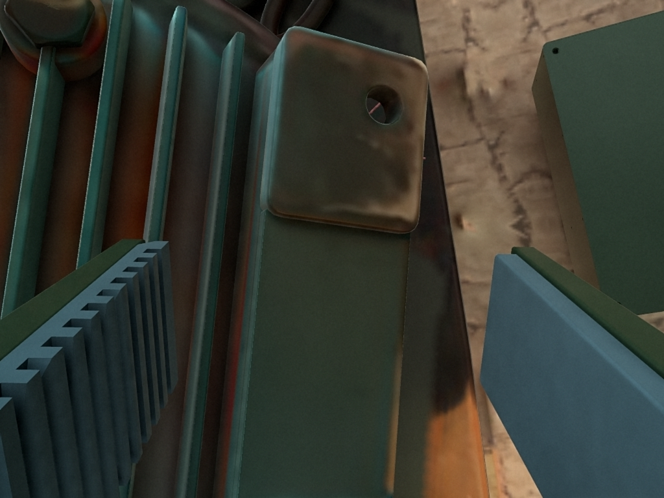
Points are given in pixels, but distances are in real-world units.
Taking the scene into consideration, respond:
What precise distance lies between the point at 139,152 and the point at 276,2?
0.196m

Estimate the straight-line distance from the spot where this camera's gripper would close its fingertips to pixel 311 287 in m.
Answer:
0.058

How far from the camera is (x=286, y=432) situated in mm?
136

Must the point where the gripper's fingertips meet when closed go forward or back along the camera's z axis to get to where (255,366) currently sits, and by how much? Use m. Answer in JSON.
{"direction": "forward", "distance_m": 0.051}

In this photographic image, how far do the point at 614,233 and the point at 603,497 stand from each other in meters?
0.966

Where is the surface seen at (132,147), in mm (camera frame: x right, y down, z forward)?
(-53, -27, 137)

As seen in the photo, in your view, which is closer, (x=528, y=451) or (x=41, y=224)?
(x=528, y=451)

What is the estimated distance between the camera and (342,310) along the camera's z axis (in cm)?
14.4

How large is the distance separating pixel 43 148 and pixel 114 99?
0.066 ft

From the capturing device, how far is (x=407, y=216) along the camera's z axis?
0.149m

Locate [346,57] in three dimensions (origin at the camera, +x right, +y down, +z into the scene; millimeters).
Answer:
(4, -54, 146)

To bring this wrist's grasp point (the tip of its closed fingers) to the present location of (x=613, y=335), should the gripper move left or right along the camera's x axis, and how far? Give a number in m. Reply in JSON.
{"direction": "right", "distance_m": 0.029}

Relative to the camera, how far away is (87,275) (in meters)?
0.064

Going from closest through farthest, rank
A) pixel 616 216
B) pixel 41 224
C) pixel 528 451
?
pixel 528 451 → pixel 41 224 → pixel 616 216

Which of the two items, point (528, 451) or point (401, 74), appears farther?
point (401, 74)

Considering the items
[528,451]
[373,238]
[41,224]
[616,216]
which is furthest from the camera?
[616,216]

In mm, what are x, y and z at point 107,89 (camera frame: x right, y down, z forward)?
(-53, -38, 123)

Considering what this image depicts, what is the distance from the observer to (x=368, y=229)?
0.486 feet

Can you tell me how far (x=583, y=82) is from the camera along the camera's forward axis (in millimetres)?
934

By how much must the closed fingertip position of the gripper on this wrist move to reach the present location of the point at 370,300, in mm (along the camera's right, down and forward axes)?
(11, 4, 64)

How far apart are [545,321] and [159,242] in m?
0.055

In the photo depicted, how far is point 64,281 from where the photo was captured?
0.203 feet

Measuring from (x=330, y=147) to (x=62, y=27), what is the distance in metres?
0.069

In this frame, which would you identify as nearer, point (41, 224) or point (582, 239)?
point (41, 224)

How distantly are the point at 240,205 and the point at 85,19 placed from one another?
0.064 metres

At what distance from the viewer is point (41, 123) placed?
4.60 inches

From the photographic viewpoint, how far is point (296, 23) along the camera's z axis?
0.960 feet
